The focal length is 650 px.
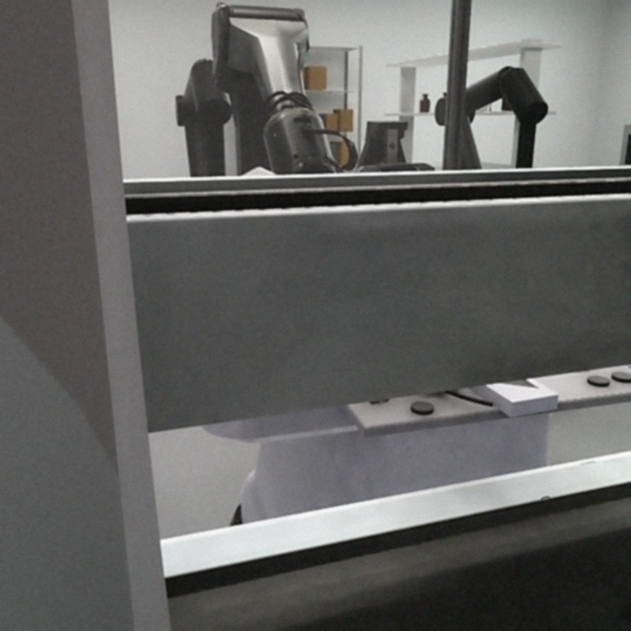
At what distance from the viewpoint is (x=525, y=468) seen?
101.7 cm

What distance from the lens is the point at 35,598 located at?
0.271 metres

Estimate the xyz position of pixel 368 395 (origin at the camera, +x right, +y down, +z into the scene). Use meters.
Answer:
(0.025, 0.038, 0.305)

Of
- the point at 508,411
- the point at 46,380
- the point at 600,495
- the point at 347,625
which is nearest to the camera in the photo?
the point at 46,380

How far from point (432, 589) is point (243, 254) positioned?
201 millimetres

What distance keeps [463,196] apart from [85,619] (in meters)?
0.252

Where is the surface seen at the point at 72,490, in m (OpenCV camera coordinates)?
(-0.099, 0.071, 0.263)

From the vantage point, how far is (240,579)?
342 mm

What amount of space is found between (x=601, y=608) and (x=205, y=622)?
7.67 inches

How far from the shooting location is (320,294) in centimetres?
28.3

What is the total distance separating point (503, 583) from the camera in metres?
0.339

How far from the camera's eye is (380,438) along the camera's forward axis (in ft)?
3.047

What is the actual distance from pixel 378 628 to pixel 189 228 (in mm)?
207

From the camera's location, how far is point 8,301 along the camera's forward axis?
0.774 ft

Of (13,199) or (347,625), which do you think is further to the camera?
(347,625)

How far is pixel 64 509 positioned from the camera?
0.265 meters

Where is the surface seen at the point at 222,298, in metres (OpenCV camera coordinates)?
(-0.039, -0.007, 0.269)

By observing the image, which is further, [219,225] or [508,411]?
[508,411]

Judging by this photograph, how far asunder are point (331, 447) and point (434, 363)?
0.677m

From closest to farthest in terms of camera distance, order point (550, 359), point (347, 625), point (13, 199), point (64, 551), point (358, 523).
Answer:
point (13, 199)
point (64, 551)
point (347, 625)
point (550, 359)
point (358, 523)

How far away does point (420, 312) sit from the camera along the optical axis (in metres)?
0.301

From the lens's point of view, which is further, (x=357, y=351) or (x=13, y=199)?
(x=357, y=351)

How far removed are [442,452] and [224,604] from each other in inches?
26.97
